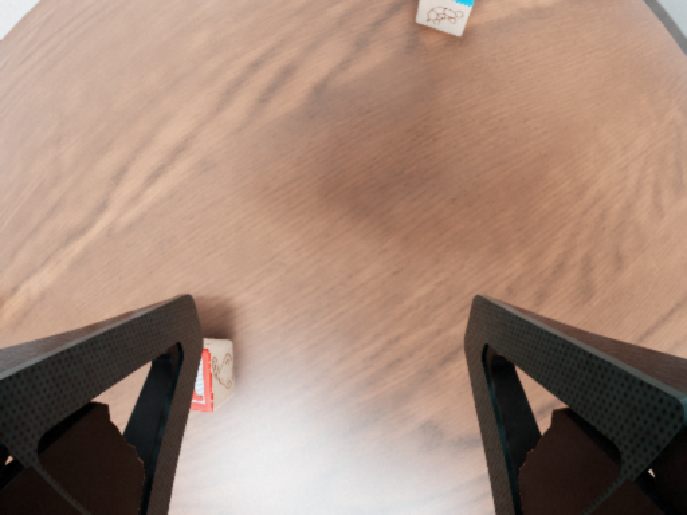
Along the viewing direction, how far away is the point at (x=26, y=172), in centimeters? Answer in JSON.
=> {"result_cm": 19.3}
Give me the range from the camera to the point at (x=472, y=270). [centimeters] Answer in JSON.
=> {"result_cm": 17.1}
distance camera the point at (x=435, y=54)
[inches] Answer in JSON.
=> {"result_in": 7.2}
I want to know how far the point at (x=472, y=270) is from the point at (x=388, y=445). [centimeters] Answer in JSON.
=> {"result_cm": 10.2}
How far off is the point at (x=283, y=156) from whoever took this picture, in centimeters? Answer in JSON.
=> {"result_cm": 18.1}
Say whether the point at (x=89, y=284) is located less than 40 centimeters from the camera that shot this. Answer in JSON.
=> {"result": true}
